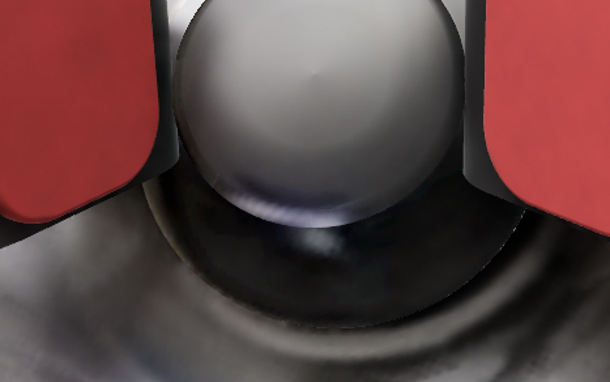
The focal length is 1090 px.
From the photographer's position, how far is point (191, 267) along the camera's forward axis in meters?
0.169

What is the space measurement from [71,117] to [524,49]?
5.5 cm

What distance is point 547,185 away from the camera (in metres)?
0.130

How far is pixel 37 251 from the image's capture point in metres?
0.178

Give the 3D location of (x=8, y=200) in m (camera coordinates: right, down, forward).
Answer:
(-0.034, 0.001, 0.129)

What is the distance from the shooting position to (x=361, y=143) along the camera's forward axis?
14.5 centimetres

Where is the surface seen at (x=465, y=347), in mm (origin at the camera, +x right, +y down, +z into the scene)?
(24, 23, 161)

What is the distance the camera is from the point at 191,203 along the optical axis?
169 mm

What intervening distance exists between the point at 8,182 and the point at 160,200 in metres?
0.044

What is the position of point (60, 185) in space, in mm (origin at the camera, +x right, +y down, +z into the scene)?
(-29, -1, 136)

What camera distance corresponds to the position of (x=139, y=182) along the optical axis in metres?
0.152

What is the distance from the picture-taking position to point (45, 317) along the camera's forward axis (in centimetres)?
17.6

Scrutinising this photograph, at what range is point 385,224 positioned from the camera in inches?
6.40

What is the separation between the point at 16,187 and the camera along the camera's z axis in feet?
0.425
